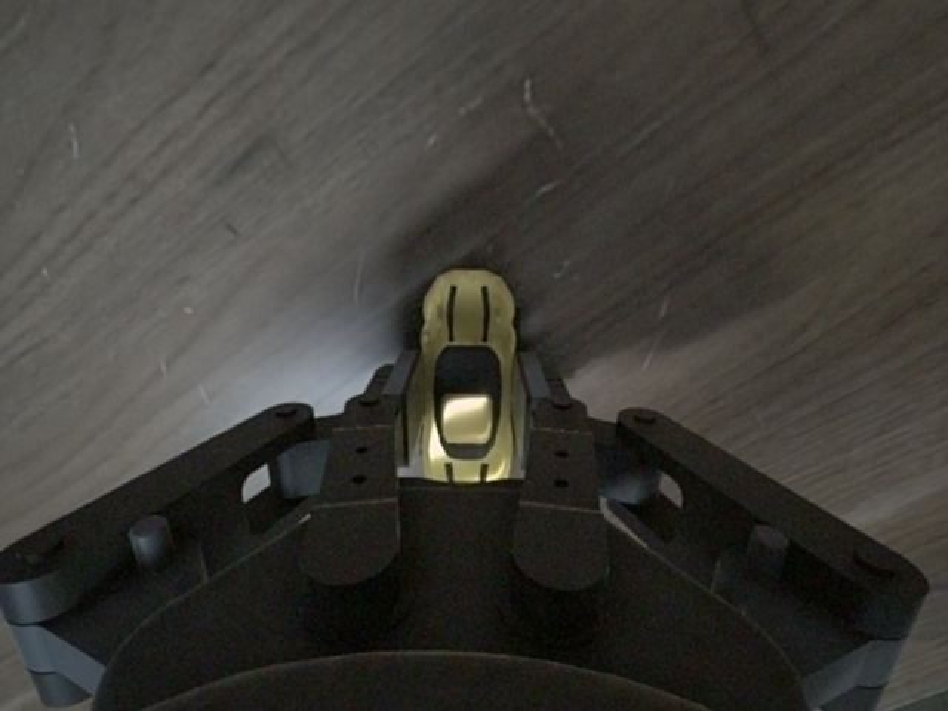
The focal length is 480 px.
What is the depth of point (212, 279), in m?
0.152
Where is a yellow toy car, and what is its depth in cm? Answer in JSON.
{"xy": [464, 405], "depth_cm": 14.3}
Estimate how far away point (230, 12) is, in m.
0.127
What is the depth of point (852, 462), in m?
0.171
